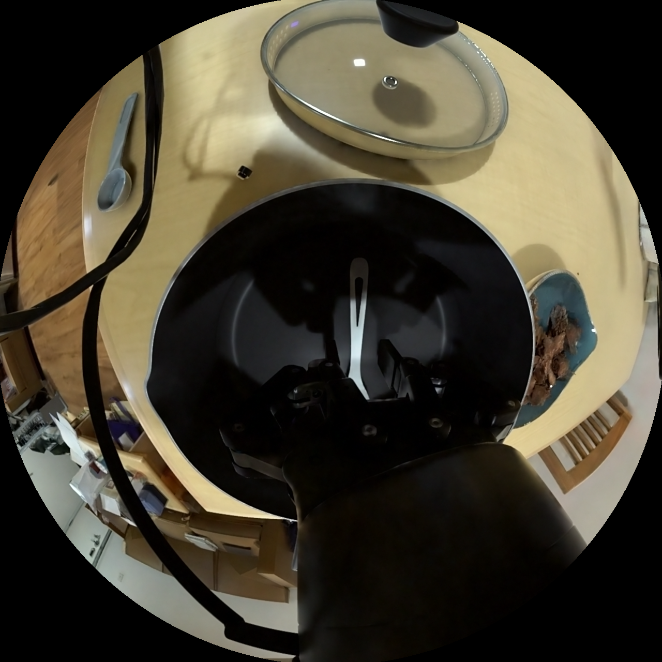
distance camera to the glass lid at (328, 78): 0.08 m
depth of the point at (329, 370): 0.12 m
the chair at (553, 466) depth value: 0.34 m
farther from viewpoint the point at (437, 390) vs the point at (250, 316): the point at (250, 316)
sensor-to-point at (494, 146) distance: 0.12 m
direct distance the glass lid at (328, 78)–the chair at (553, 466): 0.86 m
